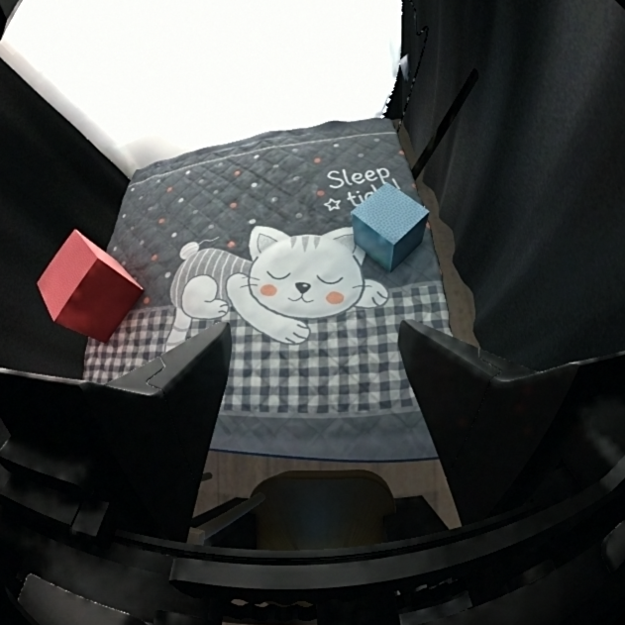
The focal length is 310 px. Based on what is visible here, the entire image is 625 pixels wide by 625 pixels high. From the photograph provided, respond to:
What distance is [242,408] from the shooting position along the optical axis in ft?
1.06

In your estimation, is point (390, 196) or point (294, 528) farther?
point (294, 528)

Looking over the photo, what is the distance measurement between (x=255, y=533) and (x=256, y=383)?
698 mm

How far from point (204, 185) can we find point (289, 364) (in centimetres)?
32.2

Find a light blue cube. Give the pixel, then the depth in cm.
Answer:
(376, 218), 30.4 cm

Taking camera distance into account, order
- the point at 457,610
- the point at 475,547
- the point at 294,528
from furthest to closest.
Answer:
1. the point at 294,528
2. the point at 457,610
3. the point at 475,547

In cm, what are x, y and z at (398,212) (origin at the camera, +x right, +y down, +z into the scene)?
(9.0, -10.2, 30.2)

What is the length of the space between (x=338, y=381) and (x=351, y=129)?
391 millimetres

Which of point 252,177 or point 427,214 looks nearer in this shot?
point 427,214

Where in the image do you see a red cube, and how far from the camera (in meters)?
(73, 293), 0.296 meters

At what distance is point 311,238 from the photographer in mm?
381

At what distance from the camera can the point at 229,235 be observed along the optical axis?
0.40 meters

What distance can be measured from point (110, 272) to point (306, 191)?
28.2cm

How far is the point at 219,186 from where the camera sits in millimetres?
444

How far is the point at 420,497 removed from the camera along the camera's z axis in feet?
2.76

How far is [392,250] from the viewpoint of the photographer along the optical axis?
0.30 metres

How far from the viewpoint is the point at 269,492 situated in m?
0.79

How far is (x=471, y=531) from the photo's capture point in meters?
0.04

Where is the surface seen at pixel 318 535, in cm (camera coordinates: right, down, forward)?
(2.6, 61.9, 71.5)
